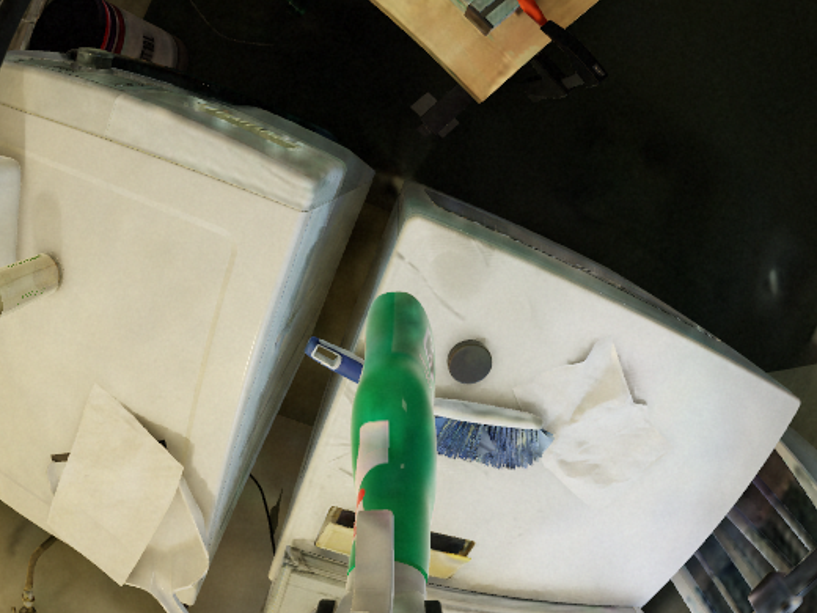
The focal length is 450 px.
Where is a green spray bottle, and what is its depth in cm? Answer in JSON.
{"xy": [387, 483], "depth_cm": 19.5}
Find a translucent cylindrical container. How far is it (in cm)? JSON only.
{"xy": [24, 274], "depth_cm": 33.1}
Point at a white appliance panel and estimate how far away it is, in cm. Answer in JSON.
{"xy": [269, 170], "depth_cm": 36.1}
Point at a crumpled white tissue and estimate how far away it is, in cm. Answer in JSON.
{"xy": [586, 464], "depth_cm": 55.4}
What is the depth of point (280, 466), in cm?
135.4
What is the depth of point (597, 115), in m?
1.269
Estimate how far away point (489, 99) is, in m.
1.268
